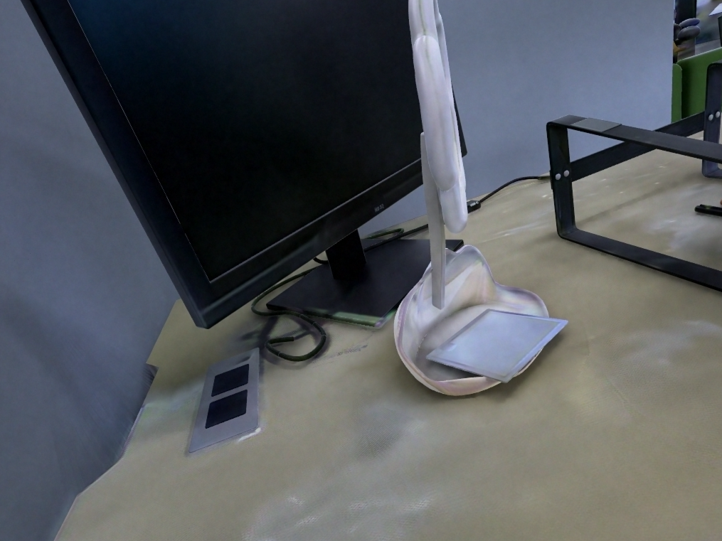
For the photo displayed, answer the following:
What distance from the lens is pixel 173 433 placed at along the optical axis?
1.248ft

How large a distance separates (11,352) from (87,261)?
0.586 feet

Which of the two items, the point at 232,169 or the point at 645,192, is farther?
the point at 645,192

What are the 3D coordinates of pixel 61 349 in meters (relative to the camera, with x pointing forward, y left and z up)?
(0.391, 0.283, -0.074)

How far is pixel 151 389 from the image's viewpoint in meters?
0.462

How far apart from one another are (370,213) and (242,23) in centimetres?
22.6

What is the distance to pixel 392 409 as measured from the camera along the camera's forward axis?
329mm

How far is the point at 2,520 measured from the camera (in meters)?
0.275

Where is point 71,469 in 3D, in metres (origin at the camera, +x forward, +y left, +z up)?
(0.350, 0.245, -0.168)

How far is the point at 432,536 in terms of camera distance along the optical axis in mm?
232

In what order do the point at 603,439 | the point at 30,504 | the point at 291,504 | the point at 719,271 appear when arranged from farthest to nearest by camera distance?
the point at 719,271, the point at 30,504, the point at 291,504, the point at 603,439

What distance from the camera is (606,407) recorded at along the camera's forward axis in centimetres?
27.5

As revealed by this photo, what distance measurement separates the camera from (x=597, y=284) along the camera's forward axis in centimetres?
40.3

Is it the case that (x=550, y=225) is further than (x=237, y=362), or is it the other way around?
(x=550, y=225)

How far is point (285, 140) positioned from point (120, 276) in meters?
0.323

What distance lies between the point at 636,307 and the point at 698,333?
51mm

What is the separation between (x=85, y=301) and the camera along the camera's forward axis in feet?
1.497
